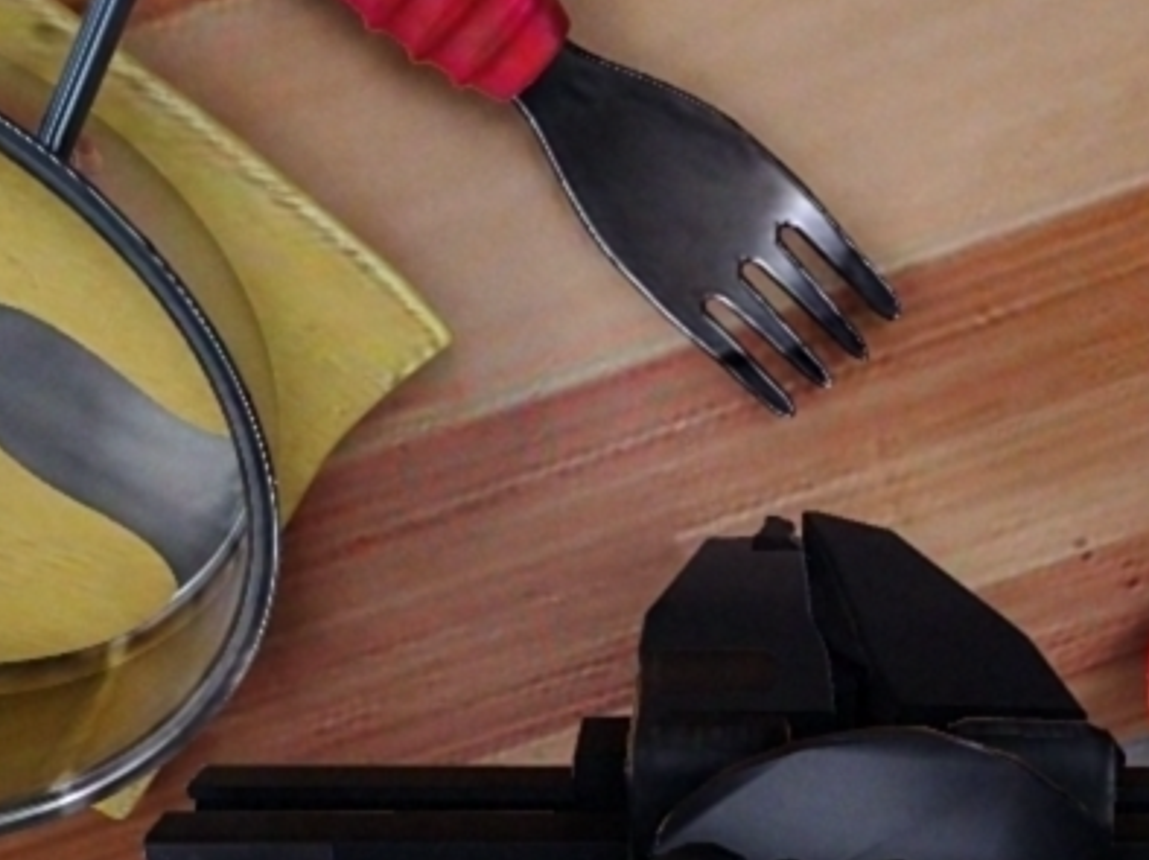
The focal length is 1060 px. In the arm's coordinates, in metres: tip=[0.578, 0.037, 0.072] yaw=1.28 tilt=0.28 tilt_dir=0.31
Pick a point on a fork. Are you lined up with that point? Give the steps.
Fork: at (689, 243)
Where the gripper would land: (724, 435)
Gap right in the image ≈ -0.005 m
Gap up in the image ≈ 0.031 m
Image right, in the arm's axes = (cos(yaw), sin(yaw)) = (cos(1.28), sin(1.28)) = (0.287, 0.958)
Image up, in the arm's axes = (-sin(yaw), cos(yaw)) = (-0.958, 0.287)
Move = gap right × image right + gap up × image up = -0.005 × (0.287, 0.958) + 0.031 × (-0.958, 0.287) = (-0.031, 0.004) m
New position = tip + move = (0.578, 0.037) + (-0.031, 0.004) = (0.547, 0.041) m
Distance to move = √((-0.031)² + 0.004²) = 0.031 m
Lined up (within 0.02 m)? 0.031 ≥ 0.02, so no
